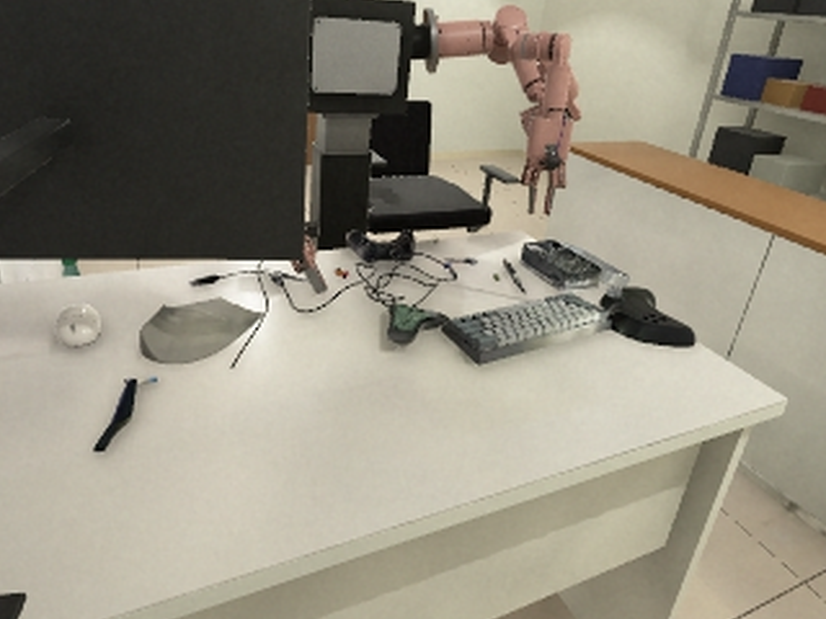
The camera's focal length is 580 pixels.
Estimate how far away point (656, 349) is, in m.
1.004
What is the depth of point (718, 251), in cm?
184.8
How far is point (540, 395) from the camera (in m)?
0.856
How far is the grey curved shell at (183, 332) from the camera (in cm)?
89.2
